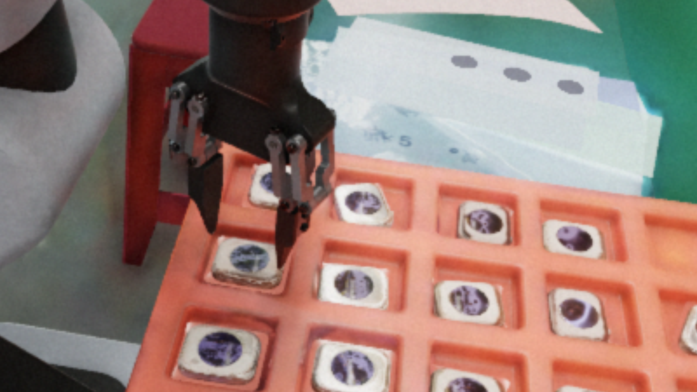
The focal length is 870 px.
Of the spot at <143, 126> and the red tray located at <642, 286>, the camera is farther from the spot at <143, 126>.
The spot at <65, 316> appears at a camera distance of 149 cm.
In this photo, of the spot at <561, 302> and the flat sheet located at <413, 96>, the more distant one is the flat sheet located at <413, 96>.
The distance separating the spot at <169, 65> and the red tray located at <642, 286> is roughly 93 cm.
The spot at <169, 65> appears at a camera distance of 134 cm.
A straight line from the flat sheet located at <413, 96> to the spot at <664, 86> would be 25 cm long.
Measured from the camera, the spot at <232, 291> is 54 cm away.
